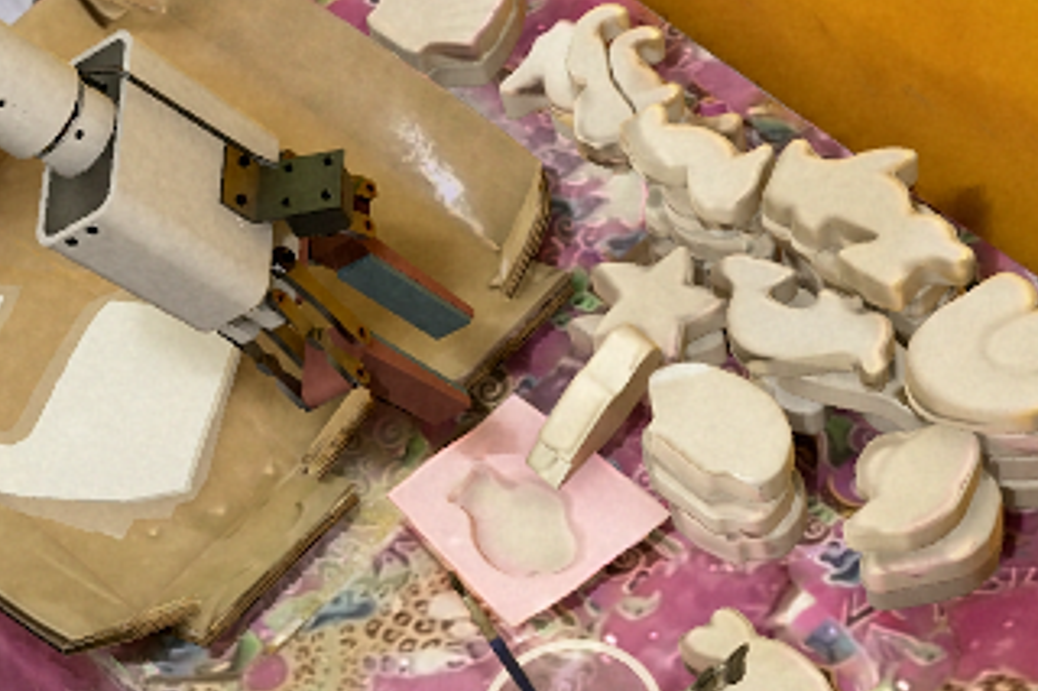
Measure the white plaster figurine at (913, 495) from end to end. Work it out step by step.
Actual span ≈ 5.0 cm
Opposite edges: (913, 431), (913, 551)
Span in the image = 551 − 431 = 120 px
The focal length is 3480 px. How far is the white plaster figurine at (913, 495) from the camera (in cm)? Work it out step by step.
Distance = focal length × actual span ÷ span in the image = 3480 × 5.0 ÷ 120 = 145.0 cm
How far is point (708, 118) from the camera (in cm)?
158.4
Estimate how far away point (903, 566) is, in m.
1.419
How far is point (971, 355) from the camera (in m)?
1.422
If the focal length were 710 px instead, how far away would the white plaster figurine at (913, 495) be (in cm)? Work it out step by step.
Distance = focal length × actual span ÷ span in the image = 710 × 5.0 ÷ 120 = 29.6 cm
